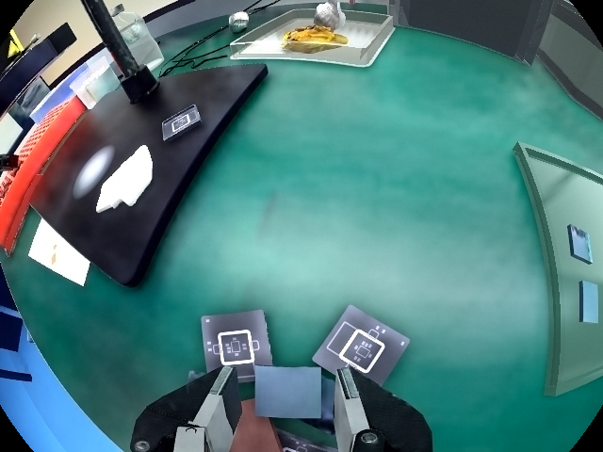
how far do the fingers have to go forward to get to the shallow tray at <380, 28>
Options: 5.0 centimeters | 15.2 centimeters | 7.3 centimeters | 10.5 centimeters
15.2 centimeters
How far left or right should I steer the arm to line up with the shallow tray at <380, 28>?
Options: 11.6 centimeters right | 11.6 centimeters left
11.6 centimeters right
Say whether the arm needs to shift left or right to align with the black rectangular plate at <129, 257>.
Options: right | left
left
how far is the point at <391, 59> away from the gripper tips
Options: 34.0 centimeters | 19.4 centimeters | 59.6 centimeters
34.0 centimeters
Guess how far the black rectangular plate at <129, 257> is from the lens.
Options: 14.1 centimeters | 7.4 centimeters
14.1 centimeters
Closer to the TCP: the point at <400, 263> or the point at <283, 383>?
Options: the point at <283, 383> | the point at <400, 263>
the point at <283, 383>
